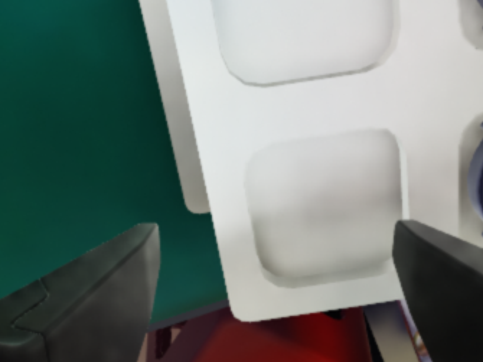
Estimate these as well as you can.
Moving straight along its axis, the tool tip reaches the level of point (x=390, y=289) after 1.4 in.
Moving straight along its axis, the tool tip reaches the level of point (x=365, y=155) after 1.7 in.
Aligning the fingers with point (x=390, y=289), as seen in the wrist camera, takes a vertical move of 1.5 in down.
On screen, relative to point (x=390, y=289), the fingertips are higher.
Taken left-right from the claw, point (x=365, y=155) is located 1.2 in to the right.
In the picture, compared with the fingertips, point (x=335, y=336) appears lower.
